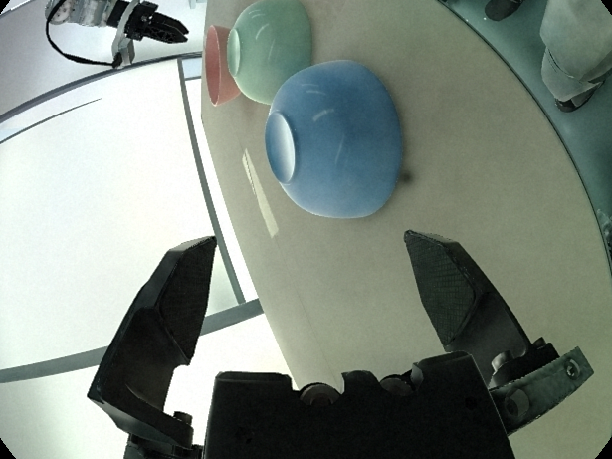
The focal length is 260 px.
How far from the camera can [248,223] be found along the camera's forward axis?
60.0 cm

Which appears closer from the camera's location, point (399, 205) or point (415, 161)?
point (415, 161)

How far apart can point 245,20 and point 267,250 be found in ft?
1.341

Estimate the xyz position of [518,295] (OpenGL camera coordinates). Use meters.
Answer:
(0.114, -0.036, -0.101)

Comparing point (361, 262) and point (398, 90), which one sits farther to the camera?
point (361, 262)

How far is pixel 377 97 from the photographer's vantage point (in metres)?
0.139

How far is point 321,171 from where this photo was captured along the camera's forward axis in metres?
0.156

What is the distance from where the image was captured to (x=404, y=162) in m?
0.154

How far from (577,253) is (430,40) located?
5.18 inches

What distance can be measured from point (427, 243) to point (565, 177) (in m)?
0.075

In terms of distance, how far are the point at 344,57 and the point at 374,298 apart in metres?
0.208

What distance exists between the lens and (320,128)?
0.144m

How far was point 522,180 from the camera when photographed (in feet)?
0.289

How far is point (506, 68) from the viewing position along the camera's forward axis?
0.075m

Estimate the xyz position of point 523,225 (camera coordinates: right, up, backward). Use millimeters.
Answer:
(106, 1, -93)

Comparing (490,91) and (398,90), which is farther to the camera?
(398,90)

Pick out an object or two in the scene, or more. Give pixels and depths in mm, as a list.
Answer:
- blue bowl (318,109): 141 mm
- green bowl (285,27): 177 mm

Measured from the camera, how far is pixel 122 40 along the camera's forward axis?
0.854 ft
